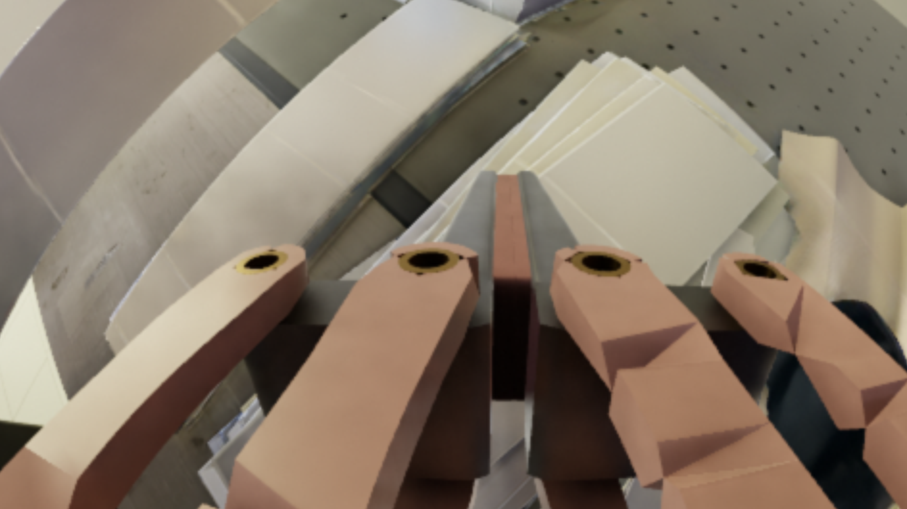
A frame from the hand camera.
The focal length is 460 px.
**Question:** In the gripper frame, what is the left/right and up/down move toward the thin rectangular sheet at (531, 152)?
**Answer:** Right 0.6 inches, down 0.5 inches.

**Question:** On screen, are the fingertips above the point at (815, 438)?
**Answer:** Yes.

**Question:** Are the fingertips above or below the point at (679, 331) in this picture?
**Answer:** Above.

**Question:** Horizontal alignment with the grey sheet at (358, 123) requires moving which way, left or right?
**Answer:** Left.

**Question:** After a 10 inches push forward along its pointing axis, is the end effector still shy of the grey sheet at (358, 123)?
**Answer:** No.

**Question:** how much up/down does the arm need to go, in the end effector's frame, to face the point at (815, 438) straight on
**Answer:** Down 4.6 inches.

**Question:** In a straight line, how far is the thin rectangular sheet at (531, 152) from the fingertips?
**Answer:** About 6.4 inches.

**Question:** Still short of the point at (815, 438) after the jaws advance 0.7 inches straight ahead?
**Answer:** Yes.

